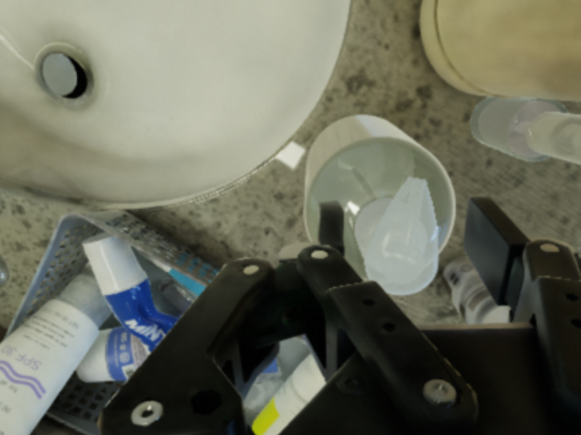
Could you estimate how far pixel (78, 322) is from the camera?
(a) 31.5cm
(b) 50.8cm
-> a
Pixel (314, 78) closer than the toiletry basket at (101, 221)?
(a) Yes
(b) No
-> b
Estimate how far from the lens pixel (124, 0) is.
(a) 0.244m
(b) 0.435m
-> b
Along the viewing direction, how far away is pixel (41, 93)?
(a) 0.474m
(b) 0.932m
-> a
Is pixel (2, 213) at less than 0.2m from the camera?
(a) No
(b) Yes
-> a
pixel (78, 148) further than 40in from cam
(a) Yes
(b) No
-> b
